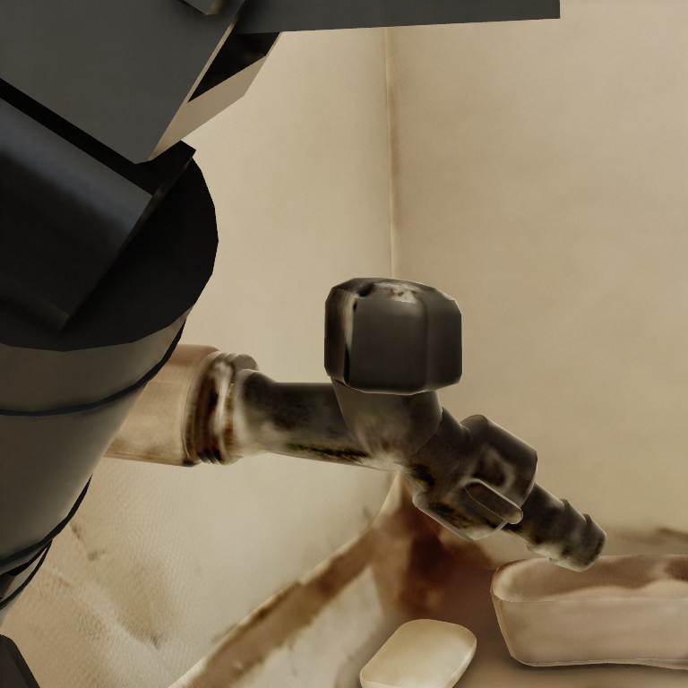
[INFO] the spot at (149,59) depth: 21cm
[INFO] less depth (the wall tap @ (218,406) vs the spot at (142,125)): The spot at (142,125)
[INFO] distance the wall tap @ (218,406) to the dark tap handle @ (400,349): 6cm
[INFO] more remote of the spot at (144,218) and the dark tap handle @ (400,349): The dark tap handle @ (400,349)
